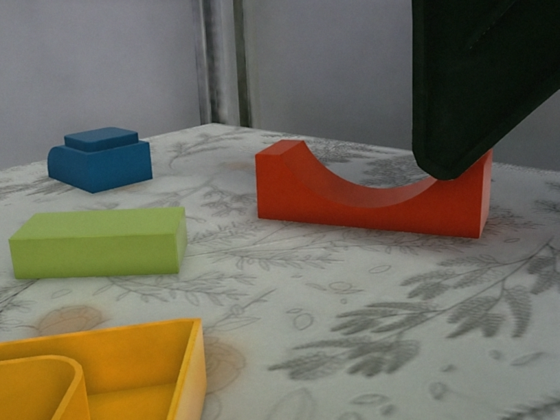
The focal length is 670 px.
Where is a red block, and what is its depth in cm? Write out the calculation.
Pixel: (420, 210)
Opposite edges: (256, 183), (489, 193)
Apparent span = sqrt((489 - 256)**2 + (193 - 183)**2) = 233 px
Physical span ~ 7.7 cm
Distance = focal length * physical span / apparent span = 670 * 7.7 / 233 = 22.1 cm
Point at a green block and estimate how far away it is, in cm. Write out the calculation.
Pixel: (49, 240)
Opposite edges: (9, 246), (187, 240)
Apparent span = sqrt((187 - 9)**2 + (246 - 240)**2) = 178 px
Physical span ~ 5.4 cm
Distance = focal length * physical span / apparent span = 670 * 5.4 / 178 = 20.3 cm
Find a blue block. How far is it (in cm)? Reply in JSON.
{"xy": [91, 159], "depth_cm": 28.8}
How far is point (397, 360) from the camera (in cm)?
14.5
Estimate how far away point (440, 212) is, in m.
0.212
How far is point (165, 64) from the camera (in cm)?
42.7
